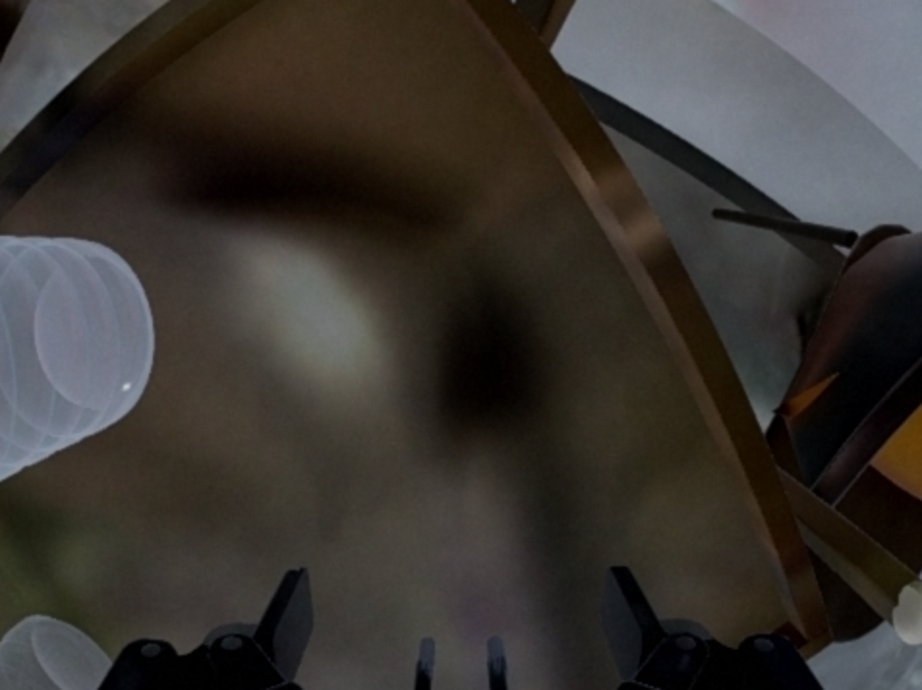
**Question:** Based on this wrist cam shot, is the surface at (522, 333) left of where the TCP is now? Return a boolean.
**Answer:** false

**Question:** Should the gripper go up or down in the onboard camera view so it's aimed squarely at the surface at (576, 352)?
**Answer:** up

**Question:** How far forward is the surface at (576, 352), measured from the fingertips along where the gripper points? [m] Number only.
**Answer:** 0.005

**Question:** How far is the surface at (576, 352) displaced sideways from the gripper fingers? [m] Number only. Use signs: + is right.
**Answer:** +0.035

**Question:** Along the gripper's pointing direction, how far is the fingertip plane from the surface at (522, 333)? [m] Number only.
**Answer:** 0.005

